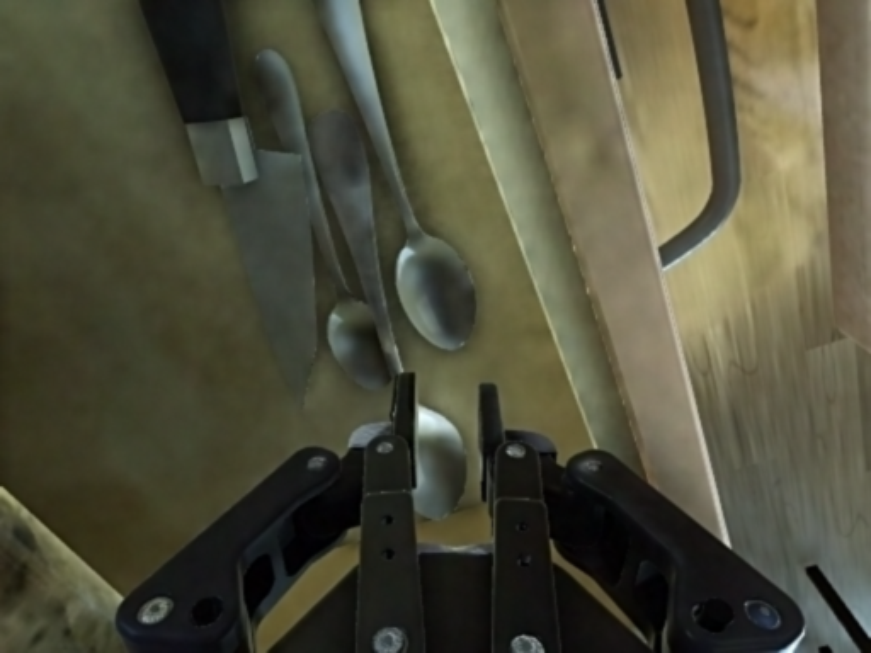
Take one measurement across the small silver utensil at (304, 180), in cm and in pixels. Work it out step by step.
True span ~ 14.5 cm
Opposite edges: (263, 49), (369, 389)
Span in the image = sqrt((369 - 263)**2 + (389 - 49)**2) = 356 px
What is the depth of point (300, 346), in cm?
24.1
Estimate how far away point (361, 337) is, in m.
0.243
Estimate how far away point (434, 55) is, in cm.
19.1
